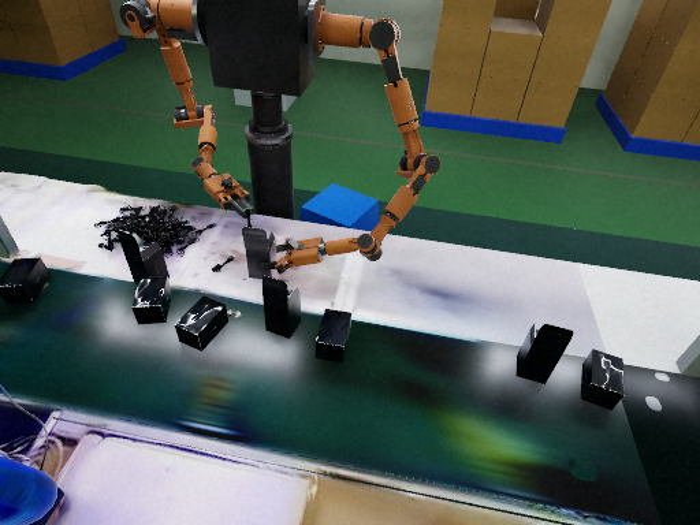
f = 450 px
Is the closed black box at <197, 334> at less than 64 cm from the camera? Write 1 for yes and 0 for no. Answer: 0
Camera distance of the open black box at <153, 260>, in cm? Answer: approximately 125.5 cm
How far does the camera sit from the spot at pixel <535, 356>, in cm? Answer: approximately 107.8 cm
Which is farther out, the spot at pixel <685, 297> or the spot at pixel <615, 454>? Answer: the spot at pixel <685, 297>
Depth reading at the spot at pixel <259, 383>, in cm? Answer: approximately 108.6 cm
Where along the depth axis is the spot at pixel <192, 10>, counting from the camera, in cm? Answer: approximately 125.9 cm
